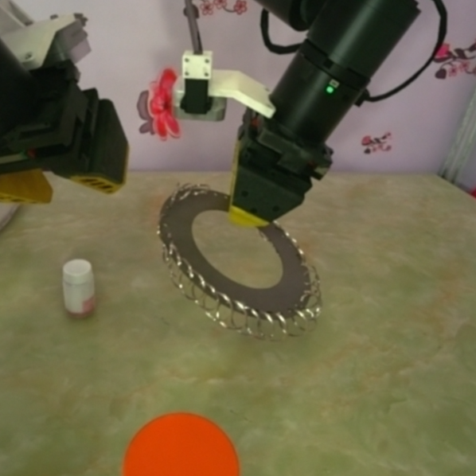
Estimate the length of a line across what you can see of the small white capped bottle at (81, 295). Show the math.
Actual span ≈ 2.8 cm
Endpoints: (64, 297), (94, 295)
Span in the image = √((94 - 64)² + (297 - 295)²) = 30 px
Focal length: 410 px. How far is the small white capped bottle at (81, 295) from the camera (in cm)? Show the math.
Depth = focal length × actual span / span in the image = 410 × 2.8 / 30 = 38.3 cm
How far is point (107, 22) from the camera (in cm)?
61.8
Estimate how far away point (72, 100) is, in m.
0.23
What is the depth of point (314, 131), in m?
0.30
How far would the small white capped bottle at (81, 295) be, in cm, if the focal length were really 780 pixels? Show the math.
Depth = focal length × actual span / span in the image = 780 × 2.8 / 30 = 72.8 cm
